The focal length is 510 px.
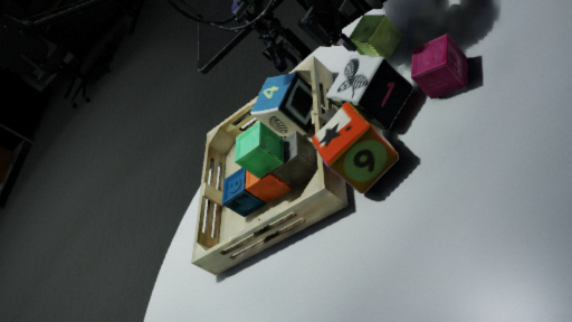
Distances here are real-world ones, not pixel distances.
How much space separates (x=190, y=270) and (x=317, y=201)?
1.094 feet

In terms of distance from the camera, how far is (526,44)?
2.113ft

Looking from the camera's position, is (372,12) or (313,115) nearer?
(313,115)

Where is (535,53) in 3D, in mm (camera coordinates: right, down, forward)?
(307, -132, 627)

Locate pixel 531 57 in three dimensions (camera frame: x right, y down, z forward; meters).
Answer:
(0.302, -0.127, 0.629)

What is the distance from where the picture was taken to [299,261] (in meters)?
0.734

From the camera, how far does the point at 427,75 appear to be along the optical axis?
2.228 ft

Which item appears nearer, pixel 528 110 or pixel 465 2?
pixel 528 110

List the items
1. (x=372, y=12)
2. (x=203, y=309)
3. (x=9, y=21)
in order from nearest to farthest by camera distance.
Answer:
(x=203, y=309) < (x=372, y=12) < (x=9, y=21)

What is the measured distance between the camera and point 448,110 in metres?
0.681

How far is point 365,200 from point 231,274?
0.884 feet

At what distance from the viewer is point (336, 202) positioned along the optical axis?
717 mm

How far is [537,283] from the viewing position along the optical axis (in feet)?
1.599

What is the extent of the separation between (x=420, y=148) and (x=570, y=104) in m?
0.185

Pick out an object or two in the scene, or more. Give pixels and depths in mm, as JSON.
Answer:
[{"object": "dark blue block", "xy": [232, 186], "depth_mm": 861}, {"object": "green block", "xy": [269, 149], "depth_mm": 776}, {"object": "magenta block", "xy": [445, 56], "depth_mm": 658}]

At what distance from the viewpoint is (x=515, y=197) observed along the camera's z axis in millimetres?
549

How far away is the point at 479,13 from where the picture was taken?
0.732 meters

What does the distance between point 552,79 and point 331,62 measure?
0.430 metres
